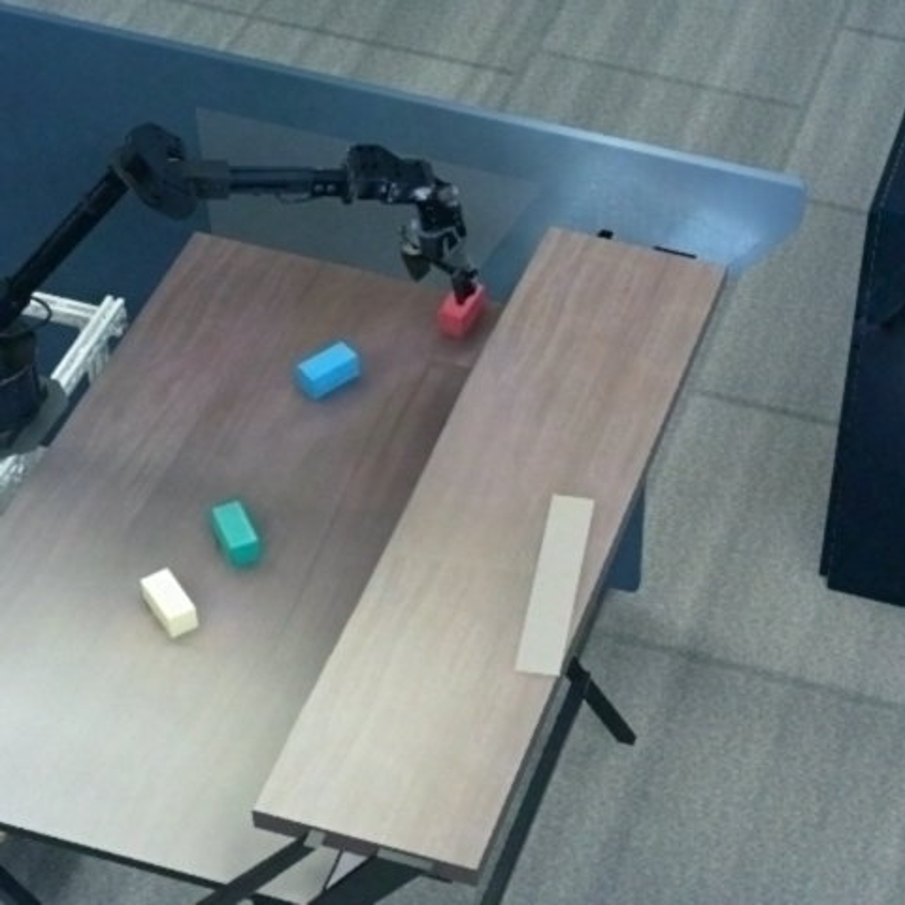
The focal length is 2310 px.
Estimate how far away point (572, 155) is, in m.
2.66
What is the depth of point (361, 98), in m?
2.69
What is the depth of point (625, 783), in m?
3.01
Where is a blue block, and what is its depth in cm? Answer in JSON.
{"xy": [332, 372], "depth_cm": 244.5}
